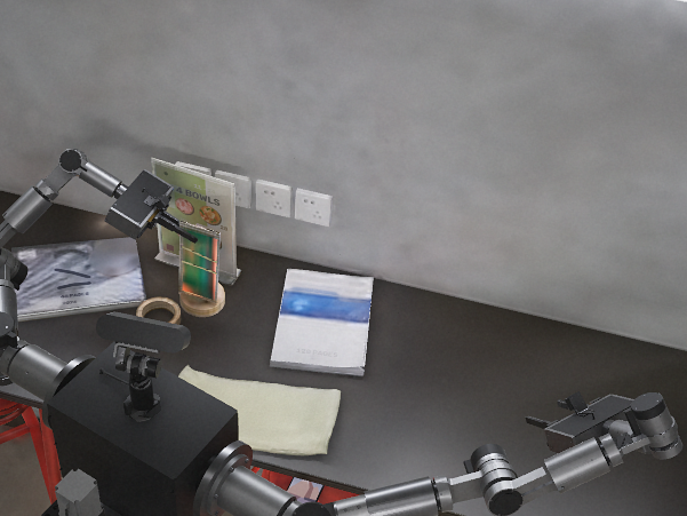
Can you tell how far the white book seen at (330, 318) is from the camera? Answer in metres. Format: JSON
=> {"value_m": 2.51}
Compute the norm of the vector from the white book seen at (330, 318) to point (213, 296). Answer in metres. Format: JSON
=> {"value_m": 0.29}
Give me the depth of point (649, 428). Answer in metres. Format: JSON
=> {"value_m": 1.70}
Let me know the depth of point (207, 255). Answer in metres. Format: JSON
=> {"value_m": 2.33}
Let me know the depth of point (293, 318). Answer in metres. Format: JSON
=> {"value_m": 2.51}
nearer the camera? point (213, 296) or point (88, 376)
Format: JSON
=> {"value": "point (88, 376)"}
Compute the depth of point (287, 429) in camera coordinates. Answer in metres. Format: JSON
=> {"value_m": 2.29}
